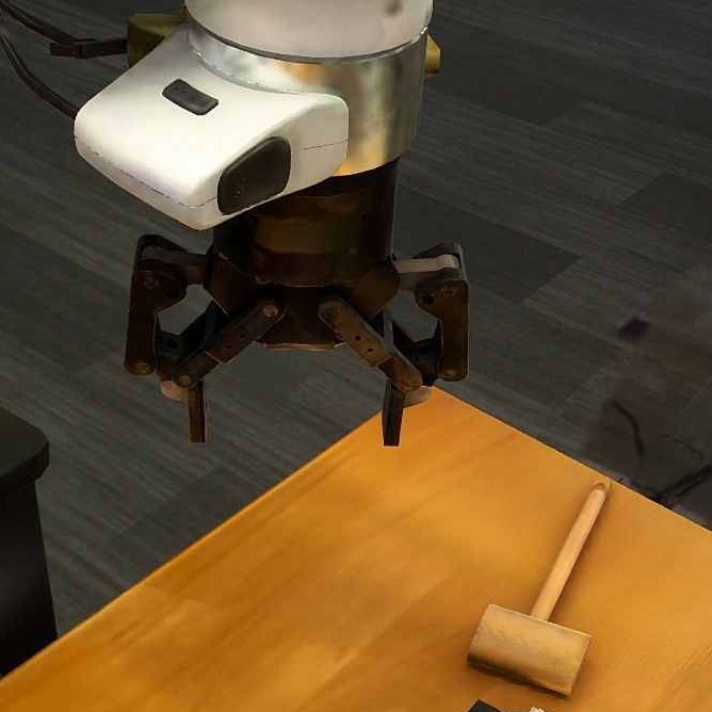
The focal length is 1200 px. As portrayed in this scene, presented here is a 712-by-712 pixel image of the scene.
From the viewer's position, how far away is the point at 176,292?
0.502m

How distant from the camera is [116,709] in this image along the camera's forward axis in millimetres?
691

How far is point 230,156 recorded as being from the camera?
39.0cm

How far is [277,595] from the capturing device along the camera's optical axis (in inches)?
30.22

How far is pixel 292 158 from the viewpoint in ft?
1.342

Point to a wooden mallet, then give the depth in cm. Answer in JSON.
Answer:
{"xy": [541, 653], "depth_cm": 70.2}

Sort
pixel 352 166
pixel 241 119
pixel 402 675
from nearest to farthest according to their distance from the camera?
pixel 241 119 < pixel 352 166 < pixel 402 675

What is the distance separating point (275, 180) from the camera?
1.341 ft

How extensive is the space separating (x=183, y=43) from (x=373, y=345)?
0.155 m

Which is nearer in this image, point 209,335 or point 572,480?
point 209,335

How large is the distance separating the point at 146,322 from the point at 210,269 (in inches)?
1.46

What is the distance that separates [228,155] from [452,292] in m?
0.145

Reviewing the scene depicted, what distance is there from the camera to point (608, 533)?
2.707 feet

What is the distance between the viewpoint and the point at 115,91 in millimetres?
416

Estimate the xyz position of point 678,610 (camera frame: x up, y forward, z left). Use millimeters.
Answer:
(-163, 769, -207)

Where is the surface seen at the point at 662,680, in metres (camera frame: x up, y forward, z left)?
(-0.196, 0.722, -0.185)

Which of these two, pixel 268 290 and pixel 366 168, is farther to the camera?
pixel 268 290

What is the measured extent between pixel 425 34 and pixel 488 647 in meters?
0.407
